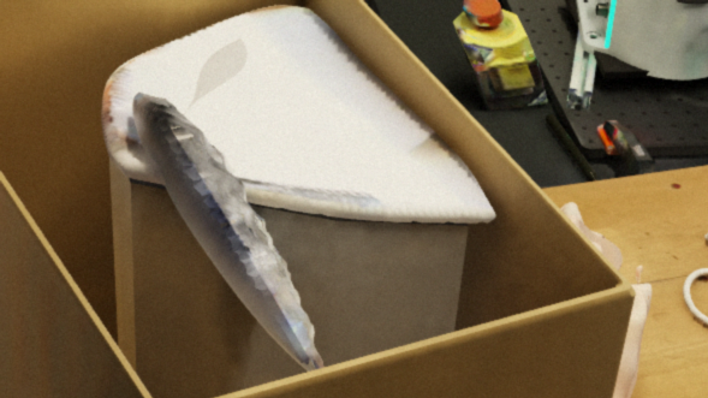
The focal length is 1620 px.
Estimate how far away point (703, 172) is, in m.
1.453
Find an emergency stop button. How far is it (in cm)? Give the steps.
Position in the image: (505, 48)
Opposite edges: (468, 64), (529, 43)
Size in pixels = sqrt((529 - 468)^2 + (64 - 43)^2) = 65 px
Actual size: about 7.1 cm
Distance from the camera = focal length * actual size / size in pixels = 1620 * 7.1 / 65 = 177.0 cm
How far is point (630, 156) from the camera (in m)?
1.641
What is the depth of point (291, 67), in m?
0.971
